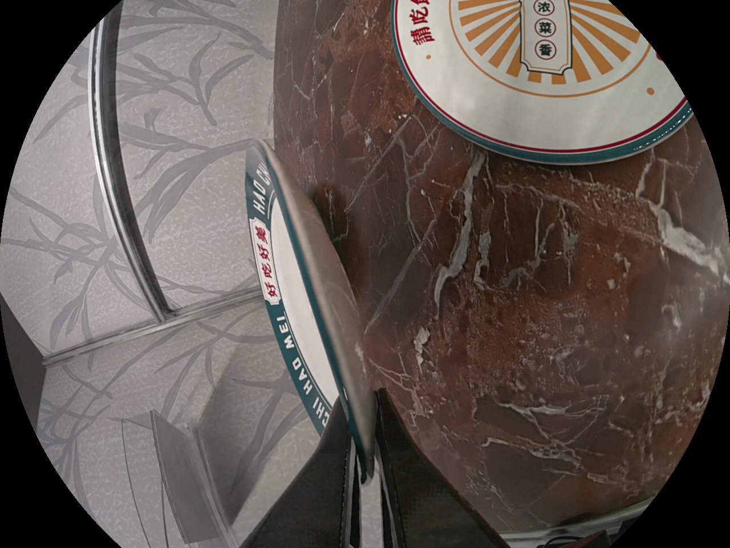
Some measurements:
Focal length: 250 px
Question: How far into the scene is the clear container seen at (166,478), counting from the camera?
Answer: 179 millimeters

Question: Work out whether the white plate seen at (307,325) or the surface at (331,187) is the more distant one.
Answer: the surface at (331,187)

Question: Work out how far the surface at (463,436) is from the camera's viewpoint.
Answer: 194 millimeters

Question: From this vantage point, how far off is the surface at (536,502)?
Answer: 118 millimeters

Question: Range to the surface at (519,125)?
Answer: 82 millimeters

